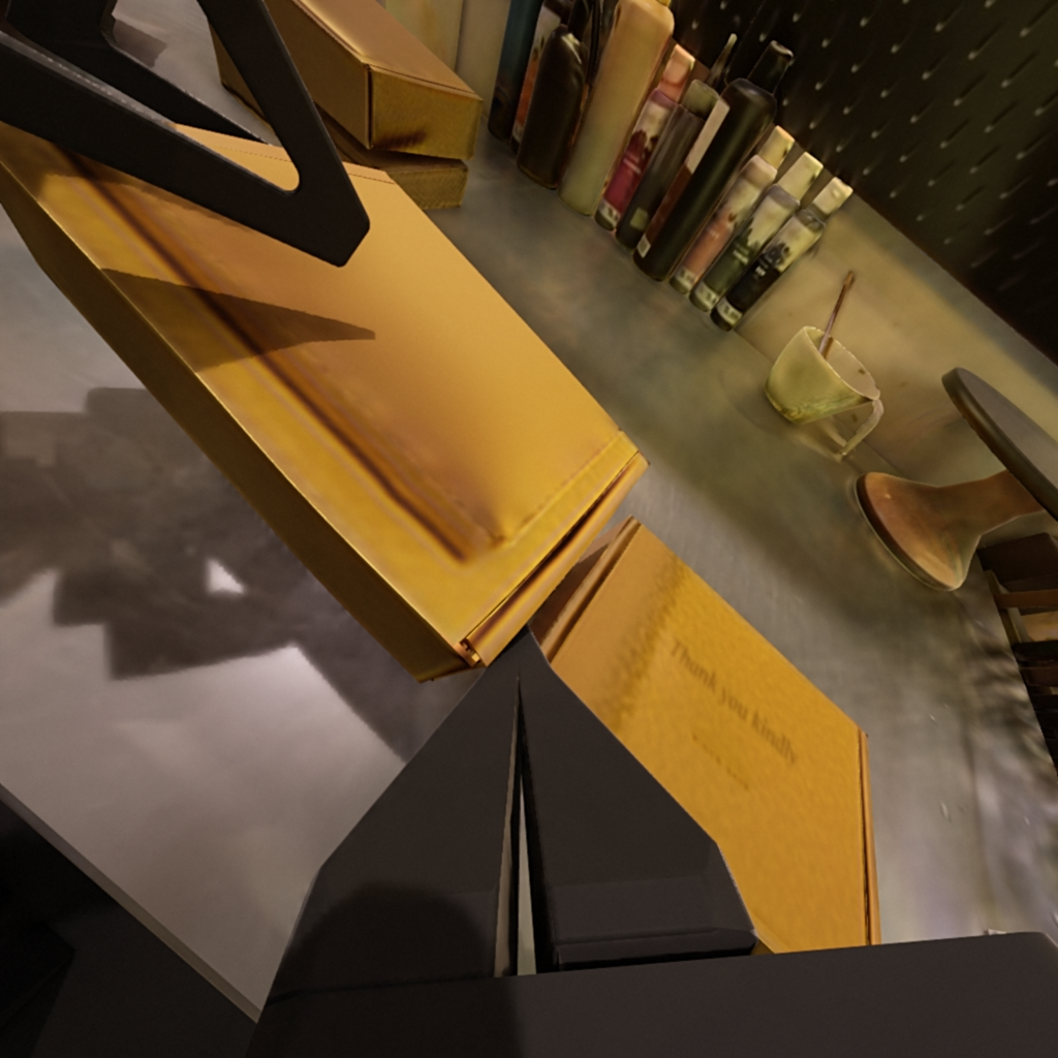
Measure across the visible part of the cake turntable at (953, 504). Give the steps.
True span ≈ 22.3 cm
Edges: (902, 566), (1027, 415)
Span in the image = √((1027 − 902)² + (566 − 415)²) = 196 px
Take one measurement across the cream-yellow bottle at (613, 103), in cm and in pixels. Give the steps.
True span ≈ 6.5 cm
Edges: (589, 95), (638, 111)
Span in the image = √((638 − 589)² + (111 − 95)²) = 52 px
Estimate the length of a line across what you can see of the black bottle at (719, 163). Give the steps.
True span ≈ 5.8 cm
Edges: (693, 147), (734, 173)
Span in the image = √((734 − 693)² + (173 − 147)²) = 49 px
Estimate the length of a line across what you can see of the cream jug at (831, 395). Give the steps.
True span ≈ 14.7 cm
Edges: (781, 353), (871, 429)
Span in the image = √((871 − 781)² + (429 − 353)²) = 118 px
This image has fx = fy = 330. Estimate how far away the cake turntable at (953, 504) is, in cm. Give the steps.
Depth = focal length × true span ÷ span in the image = 330 × 22.3 ÷ 196 = 37.5 cm
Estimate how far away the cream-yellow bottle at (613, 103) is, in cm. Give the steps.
Depth = focal length × true span ÷ span in the image = 330 × 6.5 ÷ 52 = 41.2 cm
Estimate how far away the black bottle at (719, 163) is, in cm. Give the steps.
Depth = focal length × true span ÷ span in the image = 330 × 5.8 ÷ 49 = 39.1 cm
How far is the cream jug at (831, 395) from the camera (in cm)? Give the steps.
Depth = focal length × true span ÷ span in the image = 330 × 14.7 ÷ 118 = 41.1 cm
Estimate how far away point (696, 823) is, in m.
0.038
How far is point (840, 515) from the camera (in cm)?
39.1
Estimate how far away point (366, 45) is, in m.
0.254
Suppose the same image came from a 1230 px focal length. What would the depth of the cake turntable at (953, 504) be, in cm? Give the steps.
Depth = focal length × true span ÷ span in the image = 1230 × 22.3 ÷ 196 = 139.9 cm
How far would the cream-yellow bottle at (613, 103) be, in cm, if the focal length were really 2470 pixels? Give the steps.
Depth = focal length × true span ÷ span in the image = 2470 × 6.5 ÷ 52 = 308.8 cm
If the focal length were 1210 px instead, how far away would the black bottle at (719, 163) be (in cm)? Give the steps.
Depth = focal length × true span ÷ span in the image = 1210 × 5.8 ÷ 49 = 143.2 cm
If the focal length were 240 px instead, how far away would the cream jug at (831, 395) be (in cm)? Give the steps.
Depth = focal length × true span ÷ span in the image = 240 × 14.7 ÷ 118 = 29.9 cm
